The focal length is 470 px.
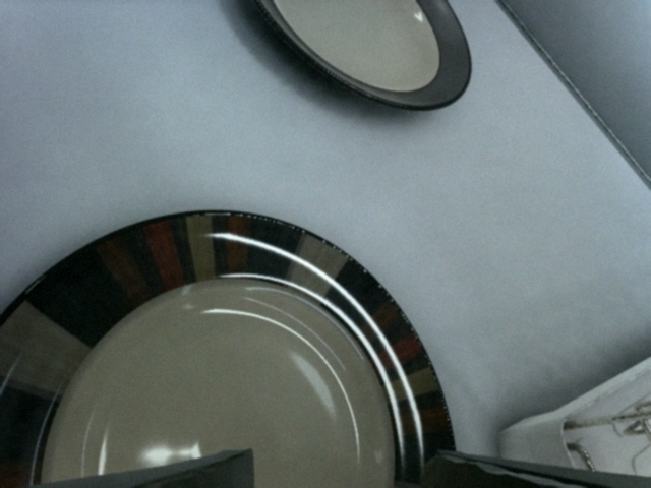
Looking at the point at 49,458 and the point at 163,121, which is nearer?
the point at 49,458

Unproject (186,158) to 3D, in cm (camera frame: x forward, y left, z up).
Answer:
(27.9, 8.2, 5.1)

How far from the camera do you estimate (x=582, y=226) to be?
470 millimetres

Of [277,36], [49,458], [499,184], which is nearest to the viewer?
[49,458]

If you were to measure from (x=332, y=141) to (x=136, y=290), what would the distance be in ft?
0.61

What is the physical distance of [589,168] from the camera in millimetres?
531

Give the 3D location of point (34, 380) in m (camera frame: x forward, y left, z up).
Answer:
(0.181, 0.111, -0.052)

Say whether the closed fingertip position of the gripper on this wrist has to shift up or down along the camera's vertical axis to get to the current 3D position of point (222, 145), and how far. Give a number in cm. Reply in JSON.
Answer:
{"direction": "up", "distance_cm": 9.7}

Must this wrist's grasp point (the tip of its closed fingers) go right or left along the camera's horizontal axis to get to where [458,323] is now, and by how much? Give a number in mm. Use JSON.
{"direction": "right", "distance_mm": 91}

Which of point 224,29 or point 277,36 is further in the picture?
point 277,36

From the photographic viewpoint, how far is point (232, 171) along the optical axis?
29.1 cm

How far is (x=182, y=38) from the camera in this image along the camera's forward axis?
31.6 cm

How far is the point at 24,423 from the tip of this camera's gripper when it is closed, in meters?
0.15

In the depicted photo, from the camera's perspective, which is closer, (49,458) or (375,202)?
(49,458)

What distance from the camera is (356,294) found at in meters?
0.27

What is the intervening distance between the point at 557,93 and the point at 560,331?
1.080 feet

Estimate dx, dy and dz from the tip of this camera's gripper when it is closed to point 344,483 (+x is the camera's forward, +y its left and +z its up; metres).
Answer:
(0.154, -0.007, -0.085)

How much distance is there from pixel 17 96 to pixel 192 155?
3.60 inches

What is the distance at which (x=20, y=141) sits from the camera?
23.6 cm

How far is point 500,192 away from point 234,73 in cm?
25.2

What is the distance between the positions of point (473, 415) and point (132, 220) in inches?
9.39

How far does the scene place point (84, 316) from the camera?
199 millimetres

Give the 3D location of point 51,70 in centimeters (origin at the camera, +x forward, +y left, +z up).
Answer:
(26.0, 15.1, 9.5)

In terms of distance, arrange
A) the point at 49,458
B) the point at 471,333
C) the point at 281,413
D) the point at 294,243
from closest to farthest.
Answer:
the point at 49,458 → the point at 281,413 → the point at 294,243 → the point at 471,333

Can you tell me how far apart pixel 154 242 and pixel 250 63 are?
0.17 meters

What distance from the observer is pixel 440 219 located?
36.9 cm

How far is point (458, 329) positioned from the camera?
12.96 inches
